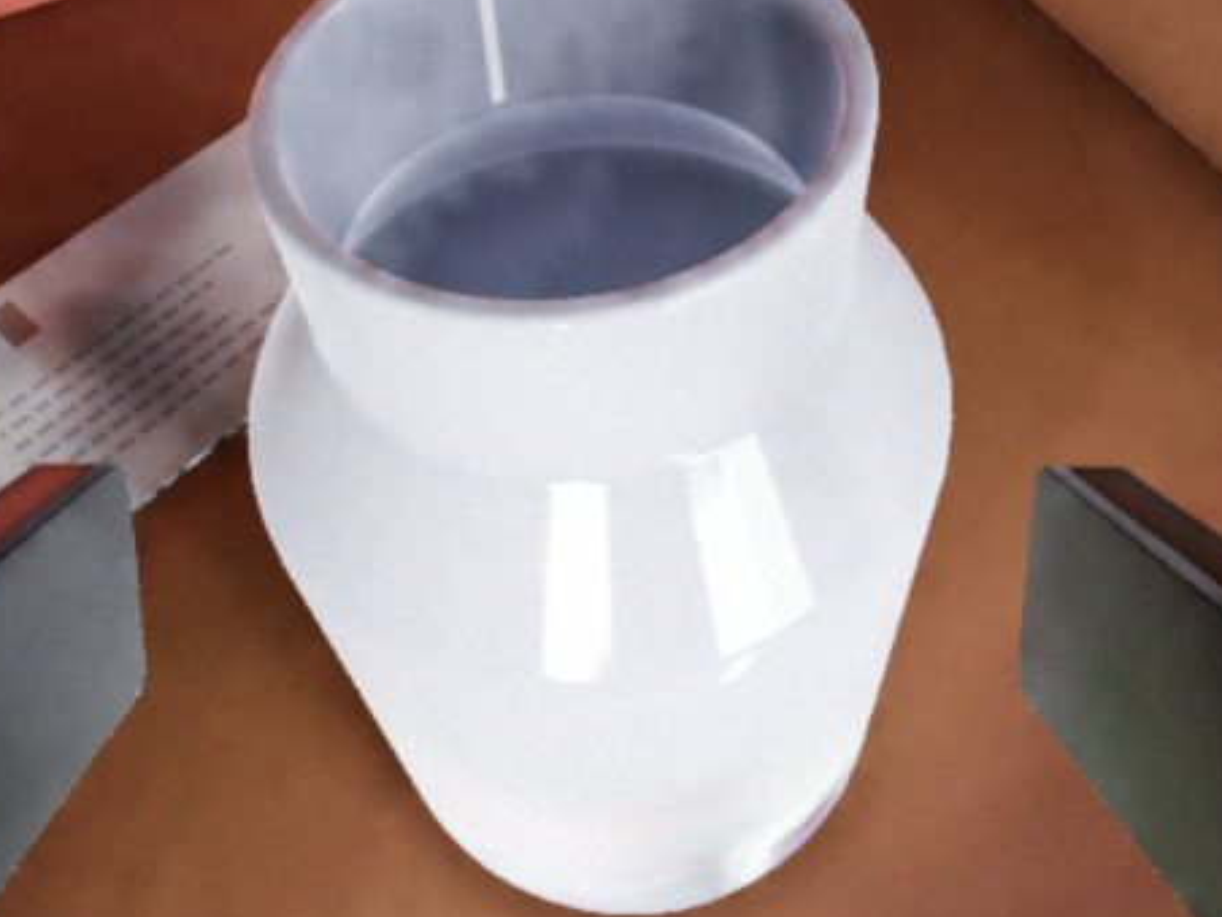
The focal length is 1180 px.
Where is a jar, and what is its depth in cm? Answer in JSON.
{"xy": [525, 277], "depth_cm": 19.3}
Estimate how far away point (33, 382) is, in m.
0.285
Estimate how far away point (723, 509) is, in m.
0.116
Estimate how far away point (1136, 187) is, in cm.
29.3
